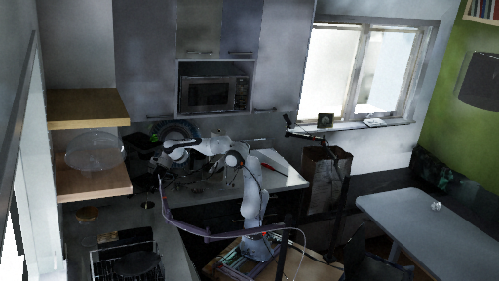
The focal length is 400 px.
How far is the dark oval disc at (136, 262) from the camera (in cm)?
188.3
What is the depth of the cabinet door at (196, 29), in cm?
259.6
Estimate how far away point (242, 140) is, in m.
3.500
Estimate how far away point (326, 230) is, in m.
3.736
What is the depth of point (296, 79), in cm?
301.7
